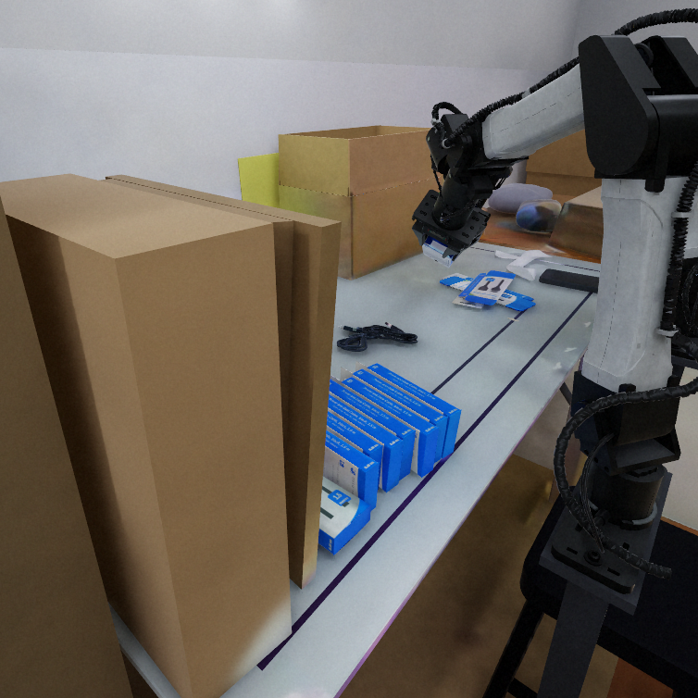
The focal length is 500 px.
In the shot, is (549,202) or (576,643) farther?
(549,202)

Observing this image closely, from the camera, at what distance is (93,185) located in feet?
1.27

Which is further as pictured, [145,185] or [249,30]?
[249,30]

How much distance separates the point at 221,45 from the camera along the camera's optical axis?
3.340ft

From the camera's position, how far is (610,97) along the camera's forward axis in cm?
41.6

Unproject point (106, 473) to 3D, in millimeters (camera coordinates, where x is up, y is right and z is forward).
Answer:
(-84, -166, 338)

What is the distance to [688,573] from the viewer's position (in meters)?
0.88

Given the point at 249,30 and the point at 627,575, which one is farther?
the point at 249,30

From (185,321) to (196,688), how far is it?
0.943 feet

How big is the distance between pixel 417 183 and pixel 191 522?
1149 millimetres

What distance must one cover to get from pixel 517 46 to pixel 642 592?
2263mm

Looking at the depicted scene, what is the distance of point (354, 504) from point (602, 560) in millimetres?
234

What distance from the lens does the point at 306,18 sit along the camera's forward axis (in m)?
1.19

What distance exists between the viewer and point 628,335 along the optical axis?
0.47 m

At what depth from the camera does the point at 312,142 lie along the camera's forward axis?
1126 millimetres

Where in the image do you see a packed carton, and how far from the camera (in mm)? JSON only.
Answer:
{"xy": [401, 428], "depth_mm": 603}

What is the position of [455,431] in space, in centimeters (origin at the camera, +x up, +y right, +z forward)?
(-10.2, 13.2, 65.0)

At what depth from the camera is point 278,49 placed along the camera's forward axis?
3.755ft
